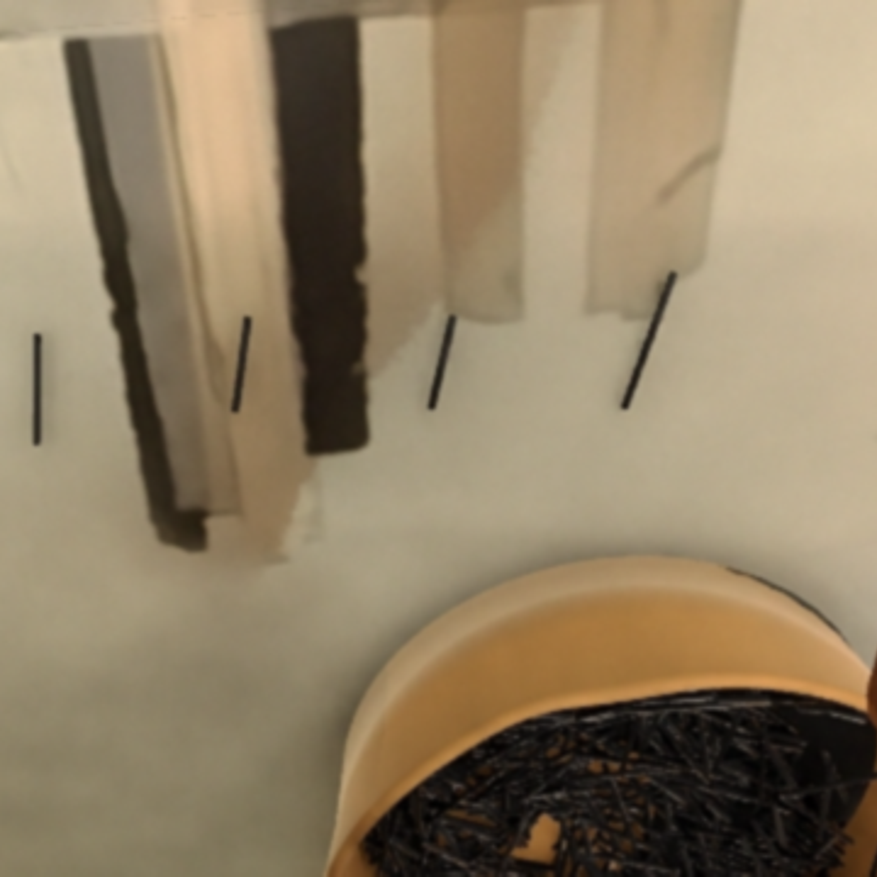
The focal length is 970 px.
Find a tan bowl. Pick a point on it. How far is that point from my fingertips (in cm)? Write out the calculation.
Where the fingertips would meet: pixel (352, 629), depth ≈ 6.6 cm
Tan bowl: pixel (429, 697), depth ≈ 20.1 cm
Ahead = object depth − fingertip depth = 20.1 − 6.6 = 13.5 cm
Right of the fingertips ≈ 1.5 cm
Down from the fingertips ≈ 4.0 cm
Distance = √(ahead² + right² + down²) = √(13.5² + 1.5² + 4.0²) = 14.2 cm
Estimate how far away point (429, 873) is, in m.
0.250
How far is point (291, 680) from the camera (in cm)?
23.2
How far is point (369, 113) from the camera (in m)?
0.169
